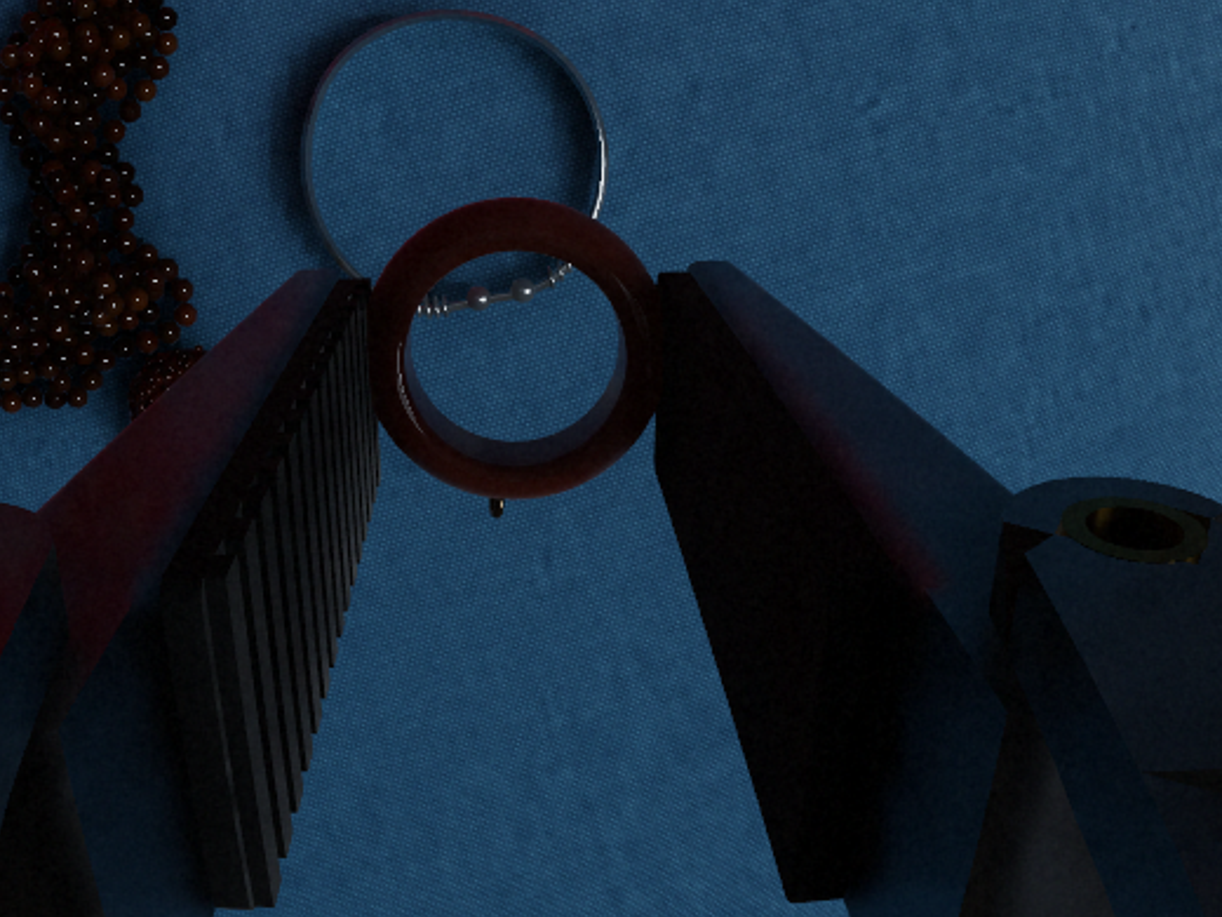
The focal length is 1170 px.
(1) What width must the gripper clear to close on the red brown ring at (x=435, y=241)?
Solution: That'd be about 2.8 cm.
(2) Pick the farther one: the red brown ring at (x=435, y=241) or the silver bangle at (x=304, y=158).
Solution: I think the silver bangle.
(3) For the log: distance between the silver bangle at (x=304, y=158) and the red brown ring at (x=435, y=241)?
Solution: Just about 9.0 cm.
